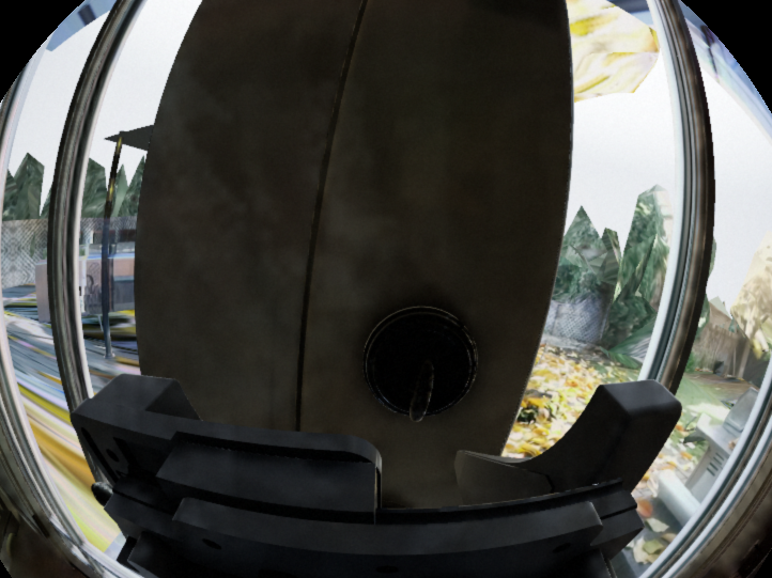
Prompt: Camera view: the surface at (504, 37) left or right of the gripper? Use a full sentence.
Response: To center on the surface at (504, 37), the arm must translate right.

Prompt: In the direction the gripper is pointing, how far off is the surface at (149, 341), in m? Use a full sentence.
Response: Moving straight along its axis, the tool tip reaches the level of the surface at (149, 341) after 0.042 meters.

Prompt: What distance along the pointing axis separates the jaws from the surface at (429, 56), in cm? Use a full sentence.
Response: The approach depth from the fingertips to the surface at (429, 56) is about 6.6 centimeters.

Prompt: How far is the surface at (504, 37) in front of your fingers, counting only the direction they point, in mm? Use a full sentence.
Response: The along-axis distance from the fingertips to the surface at (504, 37) works out to 69 millimeters.

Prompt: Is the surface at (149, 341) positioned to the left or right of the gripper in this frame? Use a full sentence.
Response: In the photo, the surface at (149, 341) is found to the left of the gripper.

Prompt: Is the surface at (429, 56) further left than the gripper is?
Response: no

